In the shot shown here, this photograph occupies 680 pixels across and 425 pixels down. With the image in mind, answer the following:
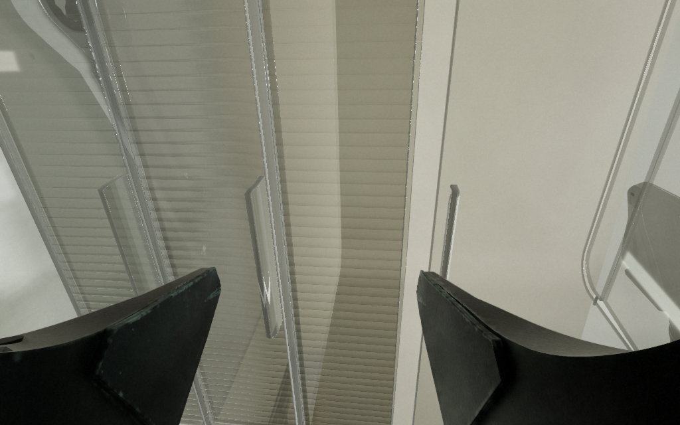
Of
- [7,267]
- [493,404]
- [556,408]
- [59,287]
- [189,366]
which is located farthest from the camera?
[59,287]

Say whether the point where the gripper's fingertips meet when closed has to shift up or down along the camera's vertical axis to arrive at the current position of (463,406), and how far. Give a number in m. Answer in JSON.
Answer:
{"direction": "down", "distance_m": 0.030}

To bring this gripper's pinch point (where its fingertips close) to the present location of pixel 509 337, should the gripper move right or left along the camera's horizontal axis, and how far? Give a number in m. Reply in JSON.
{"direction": "right", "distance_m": 0.045}

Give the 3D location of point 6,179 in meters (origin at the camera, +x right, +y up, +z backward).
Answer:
(-0.135, 0.013, -0.149)

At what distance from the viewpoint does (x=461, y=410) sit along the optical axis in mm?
99

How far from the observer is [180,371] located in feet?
0.377

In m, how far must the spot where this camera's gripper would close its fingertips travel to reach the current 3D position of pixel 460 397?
0.065

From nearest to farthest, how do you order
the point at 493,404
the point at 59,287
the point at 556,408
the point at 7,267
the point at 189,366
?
the point at 556,408
the point at 493,404
the point at 189,366
the point at 7,267
the point at 59,287

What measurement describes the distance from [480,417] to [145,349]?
0.084 meters

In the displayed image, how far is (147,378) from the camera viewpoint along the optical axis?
94mm

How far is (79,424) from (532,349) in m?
0.089

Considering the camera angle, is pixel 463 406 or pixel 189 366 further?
pixel 189 366

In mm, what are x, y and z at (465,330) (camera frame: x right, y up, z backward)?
(32, -30, -93)

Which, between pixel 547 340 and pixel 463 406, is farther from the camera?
pixel 463 406

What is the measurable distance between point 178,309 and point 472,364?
83 mm

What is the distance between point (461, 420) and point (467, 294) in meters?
0.034

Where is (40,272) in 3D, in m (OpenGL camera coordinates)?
(-0.134, -0.027, -0.166)

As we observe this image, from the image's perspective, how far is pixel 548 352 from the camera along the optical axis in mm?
64

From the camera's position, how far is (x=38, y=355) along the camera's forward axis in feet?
0.204

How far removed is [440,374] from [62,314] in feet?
0.578

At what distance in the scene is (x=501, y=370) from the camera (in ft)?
0.247

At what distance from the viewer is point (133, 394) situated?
0.290ft

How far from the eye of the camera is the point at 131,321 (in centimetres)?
8.6

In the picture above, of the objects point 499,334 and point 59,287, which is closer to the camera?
point 499,334

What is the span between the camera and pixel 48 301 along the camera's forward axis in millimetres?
170

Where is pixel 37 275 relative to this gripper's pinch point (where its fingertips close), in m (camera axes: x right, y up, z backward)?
(-0.125, -0.008, -0.025)
